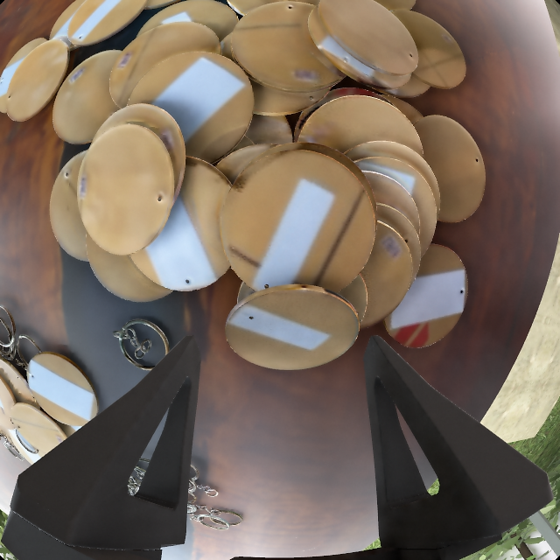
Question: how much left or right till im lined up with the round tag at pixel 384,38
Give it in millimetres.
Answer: 44 mm right

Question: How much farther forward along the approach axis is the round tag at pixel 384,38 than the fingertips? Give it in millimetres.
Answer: 61 mm

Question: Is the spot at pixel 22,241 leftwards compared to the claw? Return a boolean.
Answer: True

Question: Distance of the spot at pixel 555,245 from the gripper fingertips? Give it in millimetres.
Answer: 198 mm

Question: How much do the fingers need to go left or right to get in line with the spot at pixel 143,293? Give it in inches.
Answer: 2 in left

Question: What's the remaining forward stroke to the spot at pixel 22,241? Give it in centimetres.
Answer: 3 cm

